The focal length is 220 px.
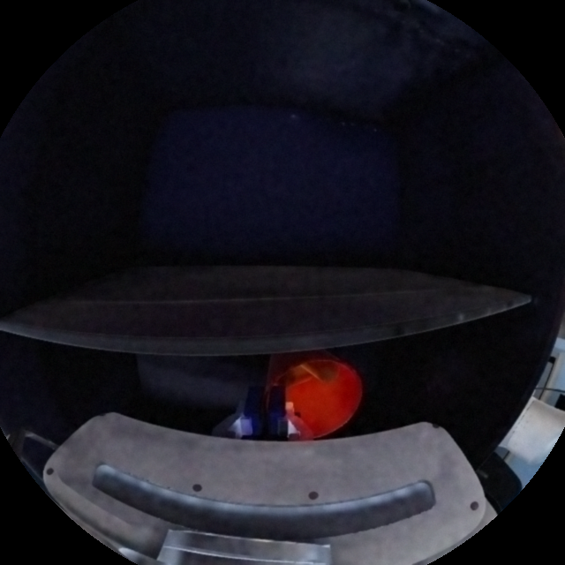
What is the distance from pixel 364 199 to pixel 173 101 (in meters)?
0.265

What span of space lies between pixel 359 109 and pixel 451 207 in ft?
0.538

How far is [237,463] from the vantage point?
71 millimetres

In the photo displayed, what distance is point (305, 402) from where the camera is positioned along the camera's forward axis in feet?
0.620

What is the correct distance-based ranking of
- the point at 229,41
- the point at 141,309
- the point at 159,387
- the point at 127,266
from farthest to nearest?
the point at 159,387
the point at 127,266
the point at 229,41
the point at 141,309

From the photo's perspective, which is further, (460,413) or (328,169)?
(328,169)

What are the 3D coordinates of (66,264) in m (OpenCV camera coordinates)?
(-0.156, -0.013, 0.103)

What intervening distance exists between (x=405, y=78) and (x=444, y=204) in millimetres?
142

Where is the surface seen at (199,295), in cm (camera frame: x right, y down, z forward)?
(-4.1, 0.6, 10.2)

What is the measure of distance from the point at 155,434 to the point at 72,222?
0.154 metres

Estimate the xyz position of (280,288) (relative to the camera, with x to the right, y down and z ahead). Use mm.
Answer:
(-1, 3, 118)

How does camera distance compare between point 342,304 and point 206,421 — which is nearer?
point 342,304

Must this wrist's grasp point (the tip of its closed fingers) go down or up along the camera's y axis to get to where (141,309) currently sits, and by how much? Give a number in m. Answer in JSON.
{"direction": "up", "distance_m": 0.077}

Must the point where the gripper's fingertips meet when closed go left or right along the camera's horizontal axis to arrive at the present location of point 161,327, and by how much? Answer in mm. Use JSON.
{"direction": "left", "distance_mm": 25}

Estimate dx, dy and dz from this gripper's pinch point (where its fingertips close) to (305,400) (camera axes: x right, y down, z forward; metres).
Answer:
(0.034, 0.027, 0.037)

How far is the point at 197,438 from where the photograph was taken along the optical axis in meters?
0.083

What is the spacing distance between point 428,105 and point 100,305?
1.120ft

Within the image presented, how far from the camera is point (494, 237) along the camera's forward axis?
109 mm

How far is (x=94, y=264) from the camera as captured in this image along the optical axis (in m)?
0.139

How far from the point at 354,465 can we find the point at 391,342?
0.200 metres

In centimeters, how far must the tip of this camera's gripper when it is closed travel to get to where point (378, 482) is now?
11.1

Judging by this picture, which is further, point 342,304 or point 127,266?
point 127,266

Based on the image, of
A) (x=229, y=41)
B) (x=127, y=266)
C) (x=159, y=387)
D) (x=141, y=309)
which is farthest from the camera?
(x=159, y=387)

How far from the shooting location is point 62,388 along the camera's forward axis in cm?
8.8

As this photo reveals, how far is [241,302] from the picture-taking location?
0.082m

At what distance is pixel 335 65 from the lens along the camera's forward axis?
0.437 ft

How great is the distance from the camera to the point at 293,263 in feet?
0.768
